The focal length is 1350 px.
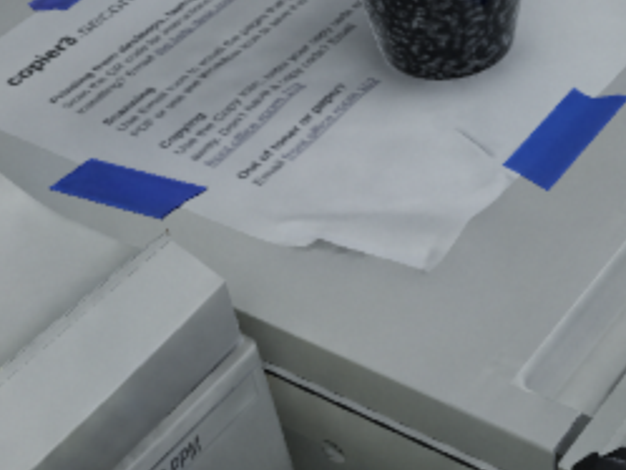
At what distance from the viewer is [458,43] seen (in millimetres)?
566

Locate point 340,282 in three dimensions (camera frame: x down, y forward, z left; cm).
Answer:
(1.8, 50.0, -1.0)

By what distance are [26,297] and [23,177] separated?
129 mm

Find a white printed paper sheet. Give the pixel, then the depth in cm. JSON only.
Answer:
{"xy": [307, 84], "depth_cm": 59.7}

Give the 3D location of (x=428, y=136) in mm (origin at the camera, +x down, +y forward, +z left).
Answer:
(-40, 557, -48)

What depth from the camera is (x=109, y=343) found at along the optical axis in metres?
0.419

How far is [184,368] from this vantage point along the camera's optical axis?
1.424 feet

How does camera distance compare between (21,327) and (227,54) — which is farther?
(227,54)

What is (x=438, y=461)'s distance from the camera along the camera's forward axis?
47.6 centimetres

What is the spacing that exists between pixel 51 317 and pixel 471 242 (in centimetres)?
15.8

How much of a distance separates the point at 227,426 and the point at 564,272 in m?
0.133

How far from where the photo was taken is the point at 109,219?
550mm

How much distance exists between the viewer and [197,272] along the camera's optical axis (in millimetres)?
440

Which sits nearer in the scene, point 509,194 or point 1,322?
point 1,322

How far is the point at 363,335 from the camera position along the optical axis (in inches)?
18.82

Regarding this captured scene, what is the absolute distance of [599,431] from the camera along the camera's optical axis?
1.422ft

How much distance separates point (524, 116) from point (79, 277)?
0.201m

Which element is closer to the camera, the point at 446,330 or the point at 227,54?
the point at 446,330
